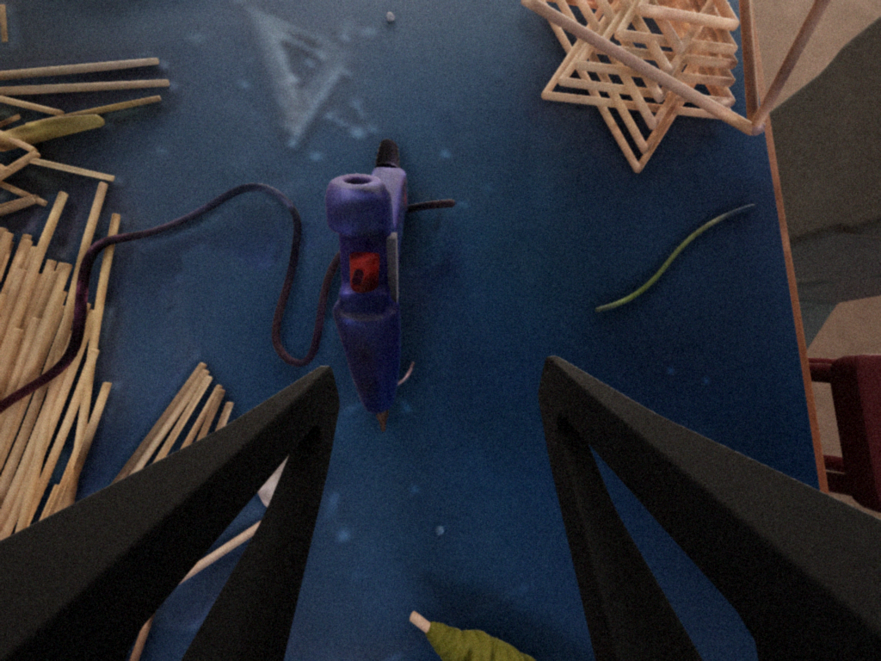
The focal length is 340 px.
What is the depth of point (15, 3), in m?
0.219
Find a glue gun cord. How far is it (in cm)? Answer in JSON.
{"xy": [234, 191], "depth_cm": 20.3}
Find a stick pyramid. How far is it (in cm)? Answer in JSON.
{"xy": [757, 114], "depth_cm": 17.4}
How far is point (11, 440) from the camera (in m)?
0.183
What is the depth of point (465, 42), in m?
0.227
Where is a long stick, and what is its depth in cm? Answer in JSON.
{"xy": [40, 71], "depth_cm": 20.7}
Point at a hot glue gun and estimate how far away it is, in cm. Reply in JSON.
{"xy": [377, 222], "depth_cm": 11.2}
